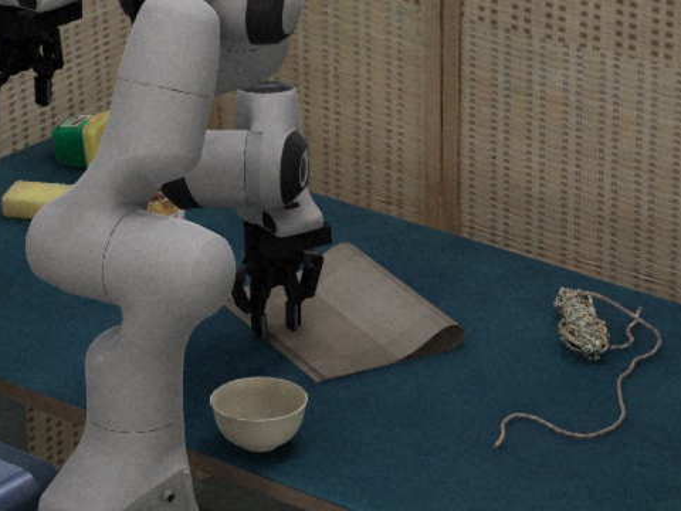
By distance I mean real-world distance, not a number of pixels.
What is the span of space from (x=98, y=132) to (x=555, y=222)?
0.680m

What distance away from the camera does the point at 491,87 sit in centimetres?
490.2

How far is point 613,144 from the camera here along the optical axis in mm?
4790

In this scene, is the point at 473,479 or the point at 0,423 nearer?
the point at 473,479

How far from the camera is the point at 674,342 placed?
433.7cm

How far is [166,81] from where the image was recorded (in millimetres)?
3707

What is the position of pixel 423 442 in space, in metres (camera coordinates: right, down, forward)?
(0.101, 0.228, 4.089)

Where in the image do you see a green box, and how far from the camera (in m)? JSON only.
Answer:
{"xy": [67, 146], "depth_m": 4.886}

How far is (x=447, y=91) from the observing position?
494.9cm

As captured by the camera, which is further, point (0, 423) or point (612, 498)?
point (0, 423)

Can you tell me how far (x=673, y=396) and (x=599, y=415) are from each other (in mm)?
108

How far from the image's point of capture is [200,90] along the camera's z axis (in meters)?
3.725

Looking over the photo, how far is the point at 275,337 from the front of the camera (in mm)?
4359

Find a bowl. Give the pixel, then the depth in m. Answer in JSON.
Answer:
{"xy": [254, 426], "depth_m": 4.018}

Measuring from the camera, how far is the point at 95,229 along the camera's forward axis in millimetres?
3732

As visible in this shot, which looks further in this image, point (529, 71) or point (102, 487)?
point (529, 71)

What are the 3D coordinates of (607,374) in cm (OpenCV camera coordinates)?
(34.0, 15.0, 425.6)

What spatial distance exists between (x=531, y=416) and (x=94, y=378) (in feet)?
2.046

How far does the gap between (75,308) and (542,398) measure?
66.5cm
